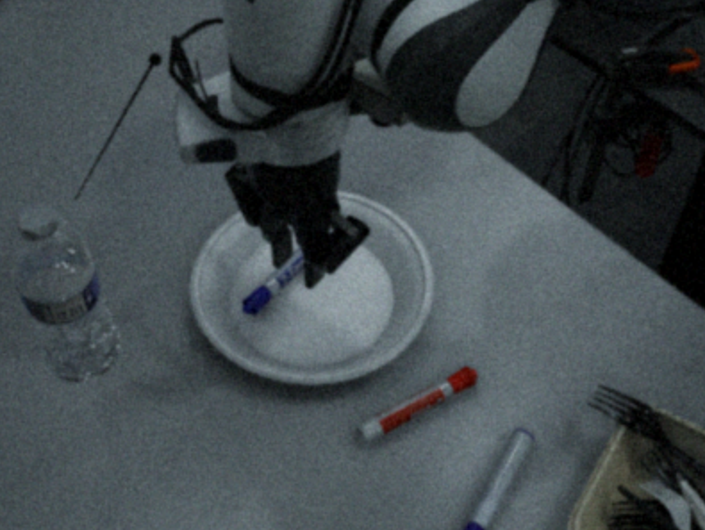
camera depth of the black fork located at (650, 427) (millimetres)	871
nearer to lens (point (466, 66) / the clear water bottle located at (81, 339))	point (466, 66)
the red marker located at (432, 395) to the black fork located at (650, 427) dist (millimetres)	184
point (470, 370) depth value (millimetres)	940
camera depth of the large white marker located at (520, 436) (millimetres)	901
